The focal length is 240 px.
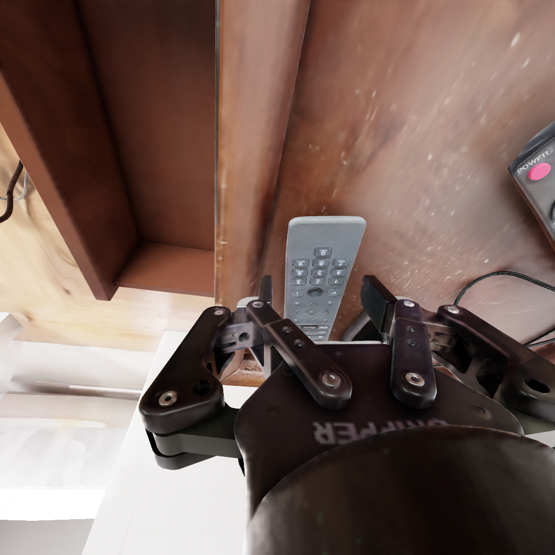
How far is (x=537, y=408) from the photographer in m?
0.073

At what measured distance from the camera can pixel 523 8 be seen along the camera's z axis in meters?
0.096

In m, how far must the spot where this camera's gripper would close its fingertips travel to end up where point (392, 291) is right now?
0.090

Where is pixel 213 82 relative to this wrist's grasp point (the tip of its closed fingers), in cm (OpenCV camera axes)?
(-8.3, -17.3, 3.5)

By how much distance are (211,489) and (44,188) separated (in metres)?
1.253

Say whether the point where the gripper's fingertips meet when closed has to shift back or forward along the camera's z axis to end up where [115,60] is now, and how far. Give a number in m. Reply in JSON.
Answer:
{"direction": "forward", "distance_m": 0.025}

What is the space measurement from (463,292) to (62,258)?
1377mm

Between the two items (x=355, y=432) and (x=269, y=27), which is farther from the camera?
(x=269, y=27)

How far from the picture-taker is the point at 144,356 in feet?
5.448

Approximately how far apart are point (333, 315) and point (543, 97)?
0.171 meters

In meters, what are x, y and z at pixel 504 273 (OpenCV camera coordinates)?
(0.186, -0.003, 0.197)

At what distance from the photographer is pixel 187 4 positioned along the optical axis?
0.574 feet

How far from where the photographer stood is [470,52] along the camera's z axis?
0.105 m

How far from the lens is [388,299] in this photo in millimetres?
130

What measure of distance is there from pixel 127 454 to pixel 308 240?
132.8cm

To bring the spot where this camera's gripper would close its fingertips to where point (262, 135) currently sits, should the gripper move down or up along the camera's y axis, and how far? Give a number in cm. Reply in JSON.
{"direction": "up", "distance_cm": 7.0}

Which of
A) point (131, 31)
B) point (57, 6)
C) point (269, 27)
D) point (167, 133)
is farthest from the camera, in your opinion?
point (167, 133)

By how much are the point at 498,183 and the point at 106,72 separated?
12.06 inches

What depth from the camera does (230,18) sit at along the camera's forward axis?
0.079 meters

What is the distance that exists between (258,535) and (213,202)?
0.942 feet

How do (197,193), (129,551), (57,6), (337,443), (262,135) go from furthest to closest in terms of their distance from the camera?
(129,551)
(197,193)
(57,6)
(262,135)
(337,443)

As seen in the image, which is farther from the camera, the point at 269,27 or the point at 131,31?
the point at 131,31

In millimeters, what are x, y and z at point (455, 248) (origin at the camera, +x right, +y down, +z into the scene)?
(135, -22, 183)

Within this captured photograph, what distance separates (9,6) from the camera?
0.132 meters

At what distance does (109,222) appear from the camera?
0.822 ft

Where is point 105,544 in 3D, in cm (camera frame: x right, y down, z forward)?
(-59.9, 93.1, 83.6)

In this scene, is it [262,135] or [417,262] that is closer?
[262,135]
